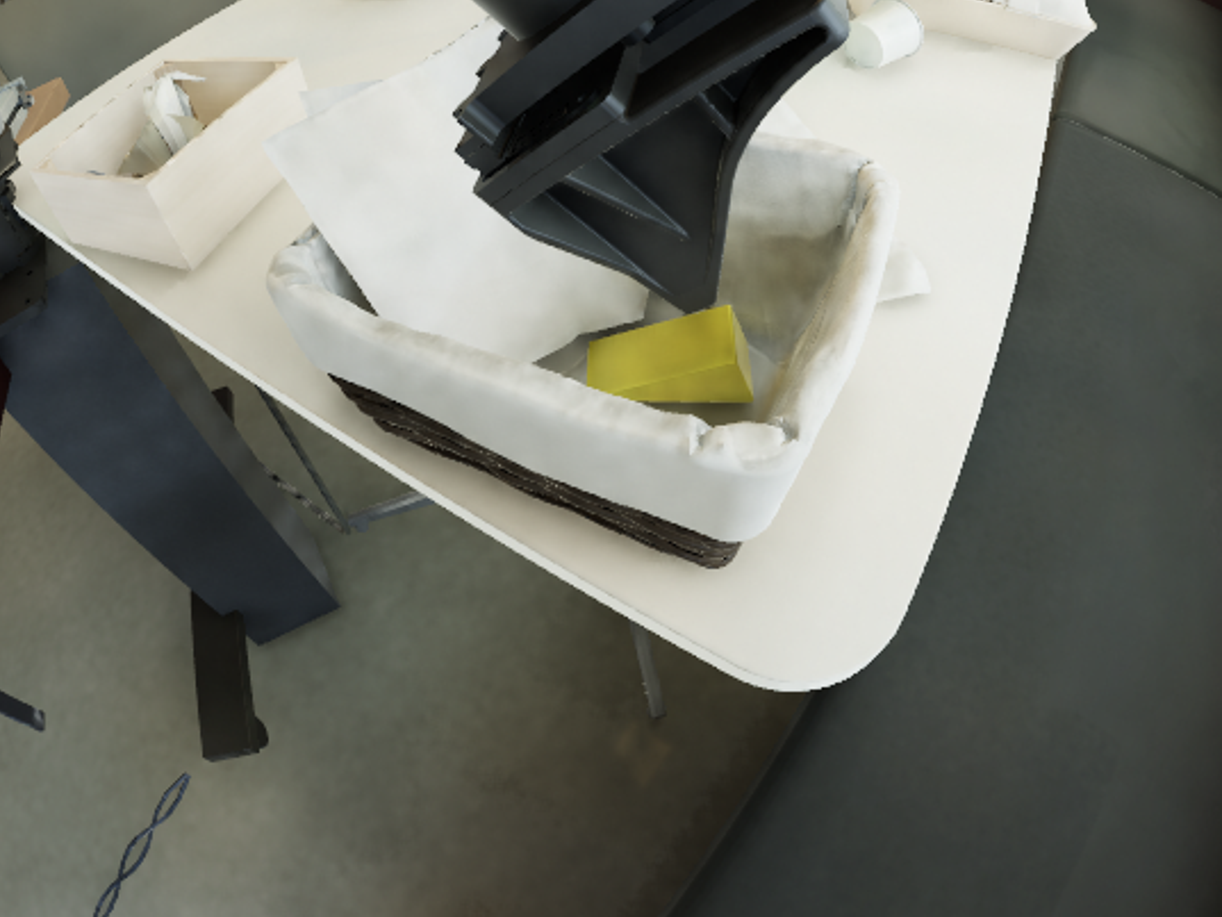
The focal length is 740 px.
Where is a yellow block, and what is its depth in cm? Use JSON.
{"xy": [713, 344], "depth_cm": 26.2}
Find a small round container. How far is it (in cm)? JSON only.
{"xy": [879, 23], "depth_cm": 42.0}
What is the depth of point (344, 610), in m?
1.018
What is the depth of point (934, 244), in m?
0.337
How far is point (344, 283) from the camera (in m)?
0.249
